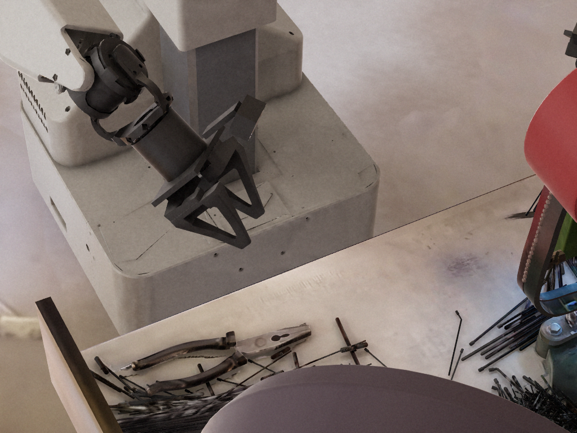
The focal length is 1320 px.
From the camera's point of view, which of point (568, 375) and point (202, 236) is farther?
point (202, 236)

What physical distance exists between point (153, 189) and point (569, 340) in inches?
39.77

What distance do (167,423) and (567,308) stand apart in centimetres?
42.0

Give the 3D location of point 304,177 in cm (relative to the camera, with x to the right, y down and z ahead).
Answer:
(2.8, -6.7, 225.9)

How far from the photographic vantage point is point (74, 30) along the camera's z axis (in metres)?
1.358

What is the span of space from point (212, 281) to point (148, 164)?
23.8 centimetres

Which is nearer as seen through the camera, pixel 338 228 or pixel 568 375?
pixel 568 375

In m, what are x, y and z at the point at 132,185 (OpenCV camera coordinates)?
(-0.266, -0.052, 2.238)

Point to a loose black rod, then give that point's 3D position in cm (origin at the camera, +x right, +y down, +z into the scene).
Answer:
[487,357], at (21.1, 15.0, 139.6)

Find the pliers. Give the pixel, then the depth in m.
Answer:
(265, 340), 1.395 m

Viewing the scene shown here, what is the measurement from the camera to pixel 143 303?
2154 mm

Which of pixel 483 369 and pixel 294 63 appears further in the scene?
pixel 294 63

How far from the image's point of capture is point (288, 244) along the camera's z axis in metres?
2.237

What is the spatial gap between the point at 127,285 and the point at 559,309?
0.959 meters

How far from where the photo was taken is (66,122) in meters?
2.184

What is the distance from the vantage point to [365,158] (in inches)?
90.28

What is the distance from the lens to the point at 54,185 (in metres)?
2.311

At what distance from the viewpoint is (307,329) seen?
4.610 ft

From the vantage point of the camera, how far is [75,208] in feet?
7.284
